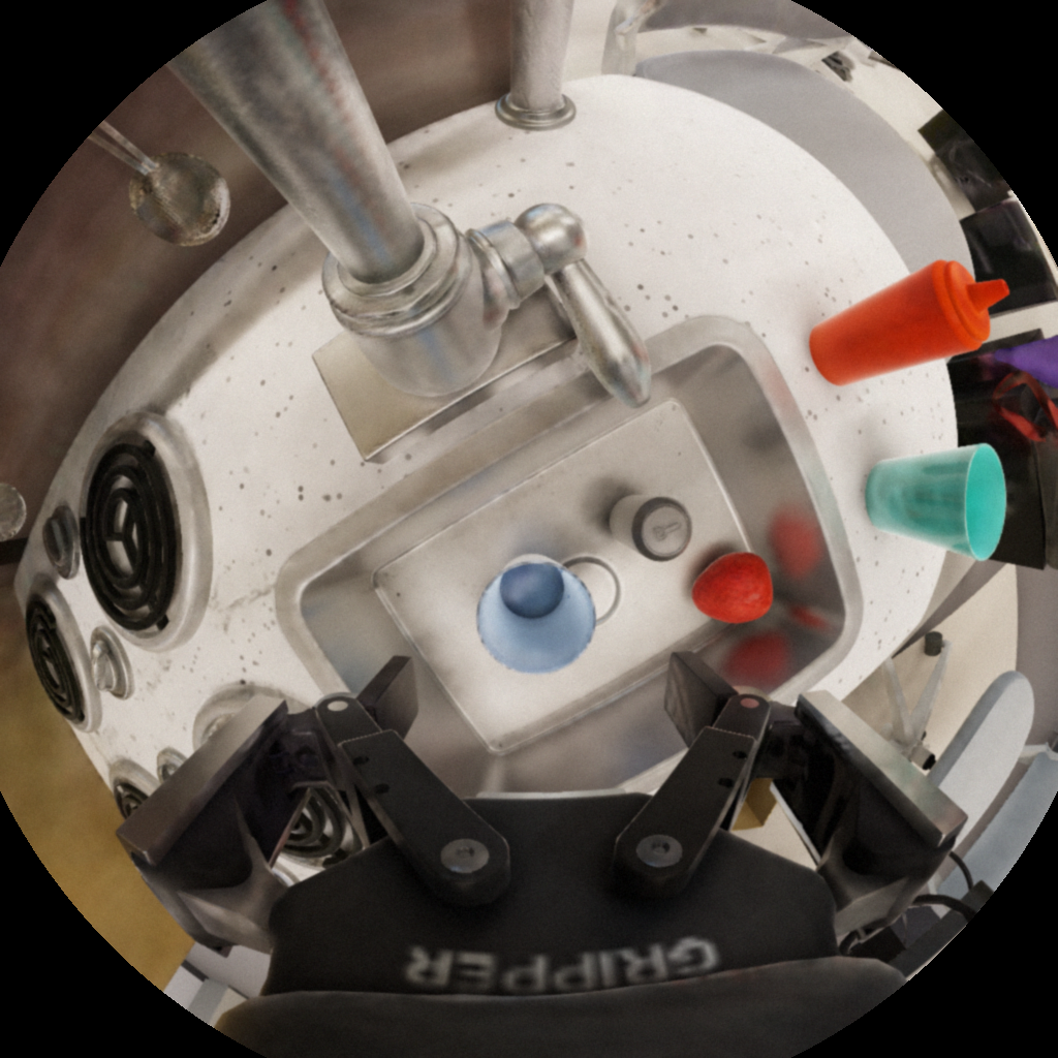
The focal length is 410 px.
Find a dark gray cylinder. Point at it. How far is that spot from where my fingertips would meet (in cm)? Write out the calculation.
Where the fingertips would meet: pixel (541, 674), depth ≈ 14.1 cm
Dark gray cylinder: pixel (662, 537), depth ≈ 16.7 cm
Forward = object depth - fingertip depth = 16.7 - 14.1 = 2.6 cm
Right of the fingertips ≈ 5.3 cm
Down from the fingertips ≈ -4.9 cm
Total distance = sqrt(forward^2 + right^2 + down^2) = sqrt(2.6^2 + 5.3^2 + (-4.9)^2) = 7.7 cm
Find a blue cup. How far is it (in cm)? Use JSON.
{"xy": [533, 590], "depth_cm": 22.2}
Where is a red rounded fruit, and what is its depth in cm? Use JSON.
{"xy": [723, 598], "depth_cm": 19.3}
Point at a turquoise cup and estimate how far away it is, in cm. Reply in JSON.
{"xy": [915, 489], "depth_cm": 11.7}
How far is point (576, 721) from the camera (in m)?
0.230
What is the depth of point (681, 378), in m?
0.183
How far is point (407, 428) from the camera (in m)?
0.134
